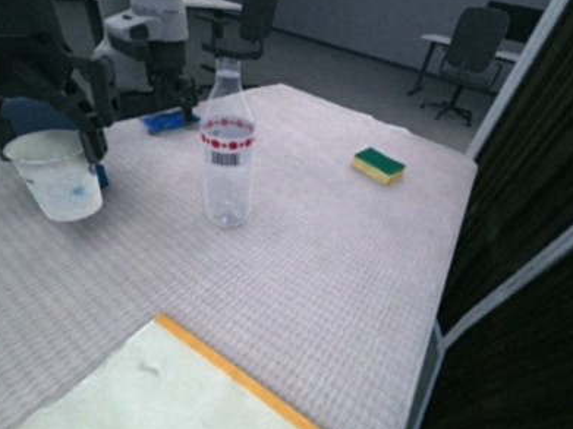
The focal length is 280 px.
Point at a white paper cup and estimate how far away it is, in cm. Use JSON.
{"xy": [52, 151], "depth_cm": 30.5}
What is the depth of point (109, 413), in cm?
22.1
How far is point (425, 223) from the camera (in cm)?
49.9
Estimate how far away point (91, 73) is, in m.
0.24
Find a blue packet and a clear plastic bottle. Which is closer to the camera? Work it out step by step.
Blue packet: at (154, 122), depth ≈ 57.8 cm
Clear plastic bottle: at (230, 151), depth ≈ 33.1 cm
Compare the depths: 33.1 < 57.8
Closer to the camera: clear plastic bottle
